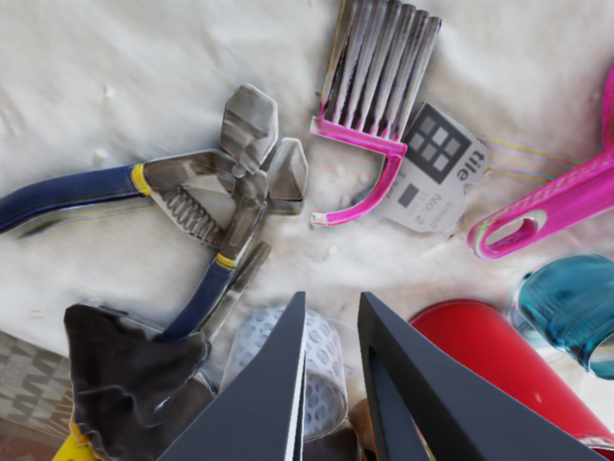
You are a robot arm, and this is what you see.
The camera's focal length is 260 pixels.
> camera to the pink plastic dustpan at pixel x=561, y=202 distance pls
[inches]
5.0 in
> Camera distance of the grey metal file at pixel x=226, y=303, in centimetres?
19.0 cm
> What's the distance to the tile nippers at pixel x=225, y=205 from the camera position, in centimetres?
14.9 cm
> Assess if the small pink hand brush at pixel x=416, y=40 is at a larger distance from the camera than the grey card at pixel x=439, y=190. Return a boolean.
false
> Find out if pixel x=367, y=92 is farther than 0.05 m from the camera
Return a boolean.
true
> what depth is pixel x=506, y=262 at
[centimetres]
18.0 cm
